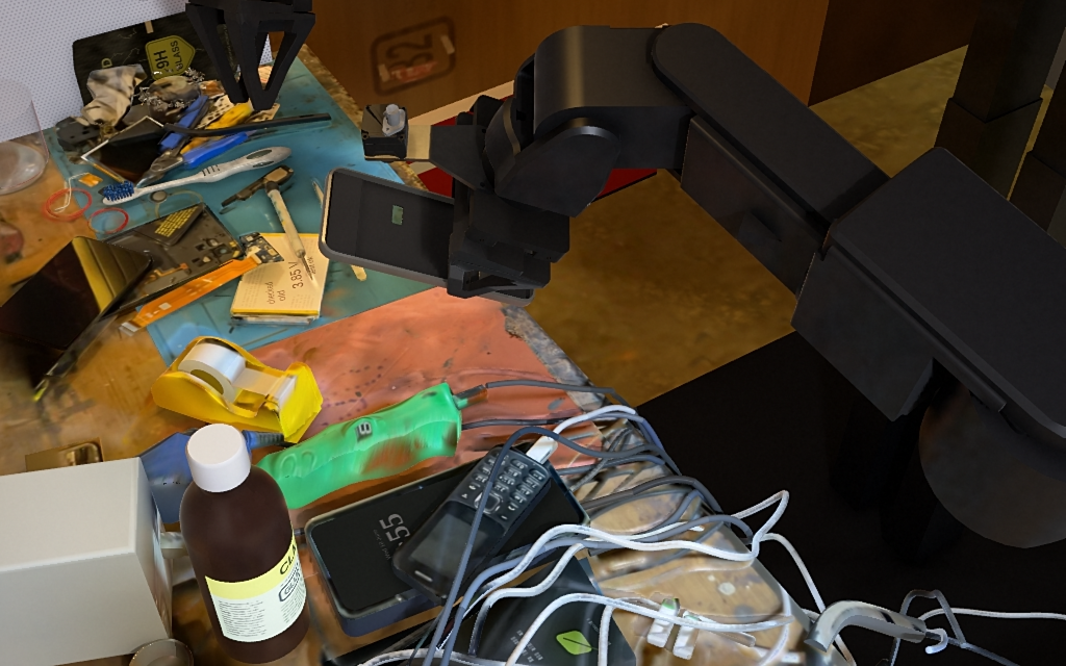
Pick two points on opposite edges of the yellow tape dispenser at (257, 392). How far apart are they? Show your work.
True size ≈ 10.6 cm
Edges: (169, 367), (319, 411)
Size in the image = √((319 − 169)² + (411 − 367)²) = 156 px
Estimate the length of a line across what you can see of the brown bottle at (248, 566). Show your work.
True size ≈ 5.4 cm
Edges: (196, 580), (297, 553)
Size in the image = √((297 − 196)² + (580 − 553)²) = 105 px
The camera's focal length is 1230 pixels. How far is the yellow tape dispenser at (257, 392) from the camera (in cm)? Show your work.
Distance from the camera = focal length × true size ÷ size in the image = 1230 × 10.6 ÷ 156 = 83.6 cm
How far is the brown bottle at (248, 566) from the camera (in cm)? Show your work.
Distance from the camera = focal length × true size ÷ size in the image = 1230 × 5.4 ÷ 105 = 63.3 cm
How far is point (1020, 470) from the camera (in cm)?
55.2
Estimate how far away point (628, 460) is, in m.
0.811
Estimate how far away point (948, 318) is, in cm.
55.8
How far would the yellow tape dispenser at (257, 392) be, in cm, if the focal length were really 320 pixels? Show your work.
Distance from the camera = focal length × true size ÷ size in the image = 320 × 10.6 ÷ 156 = 21.7 cm
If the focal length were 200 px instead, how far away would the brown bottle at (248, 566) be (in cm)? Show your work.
Distance from the camera = focal length × true size ÷ size in the image = 200 × 5.4 ÷ 105 = 10.3 cm
